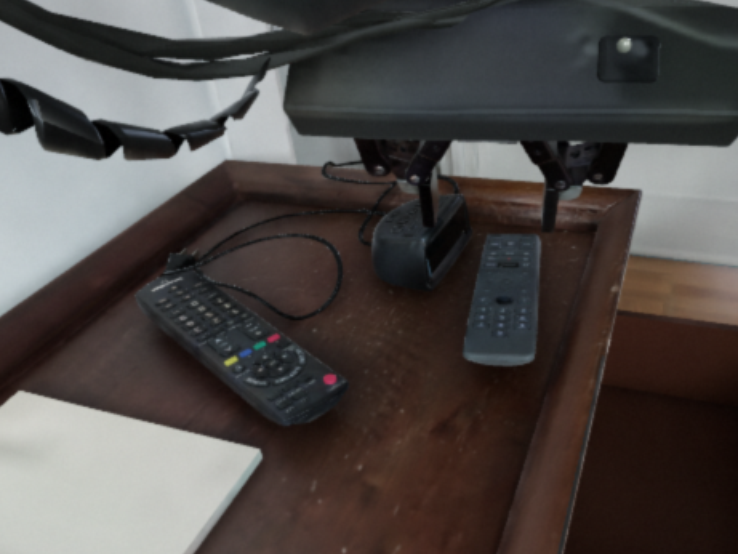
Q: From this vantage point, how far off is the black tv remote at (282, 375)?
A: 431 millimeters or so.
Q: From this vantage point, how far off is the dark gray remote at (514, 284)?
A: 489 millimeters or so.
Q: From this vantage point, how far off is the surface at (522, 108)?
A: 201 millimeters or so.
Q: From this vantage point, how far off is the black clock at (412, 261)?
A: 524 millimeters or so.
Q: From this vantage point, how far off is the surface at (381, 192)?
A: 658 millimeters or so.
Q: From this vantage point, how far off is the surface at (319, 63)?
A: 217 millimeters or so.
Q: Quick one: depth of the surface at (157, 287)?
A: The surface at (157, 287) sits about 539 millimeters away.
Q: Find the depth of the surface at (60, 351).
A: Close to 529 millimeters.
